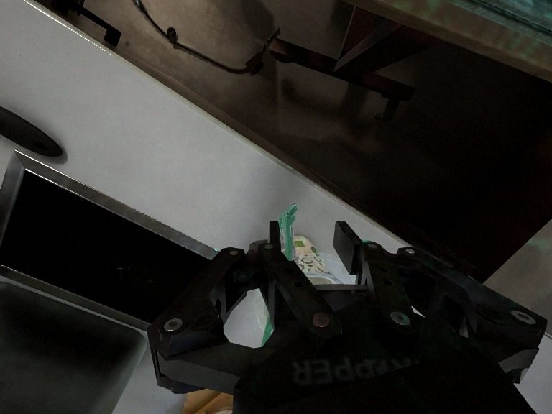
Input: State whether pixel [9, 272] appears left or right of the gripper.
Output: left
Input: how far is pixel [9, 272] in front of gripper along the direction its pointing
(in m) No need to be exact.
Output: about 0.13 m
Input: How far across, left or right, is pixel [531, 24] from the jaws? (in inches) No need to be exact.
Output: 12 in right
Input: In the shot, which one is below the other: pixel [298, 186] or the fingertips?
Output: the fingertips
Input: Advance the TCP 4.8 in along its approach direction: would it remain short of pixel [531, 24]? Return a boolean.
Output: true
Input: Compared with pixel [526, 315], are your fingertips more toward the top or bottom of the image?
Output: top
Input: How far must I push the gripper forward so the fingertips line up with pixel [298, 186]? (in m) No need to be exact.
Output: about 0.14 m
